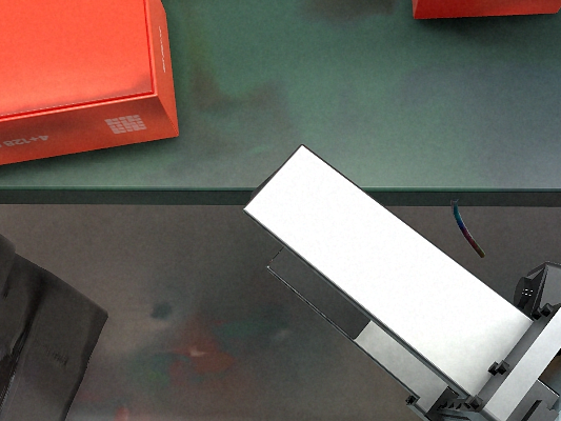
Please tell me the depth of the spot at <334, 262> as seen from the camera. ~202 millimetres
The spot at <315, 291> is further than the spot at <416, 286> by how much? ~100 millimetres
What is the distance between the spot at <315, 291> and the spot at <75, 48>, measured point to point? ~192 millimetres
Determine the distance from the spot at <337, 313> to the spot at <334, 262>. ~97 millimetres
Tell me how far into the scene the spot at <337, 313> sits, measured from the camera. ~294 millimetres
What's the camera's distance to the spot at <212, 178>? ~395 millimetres
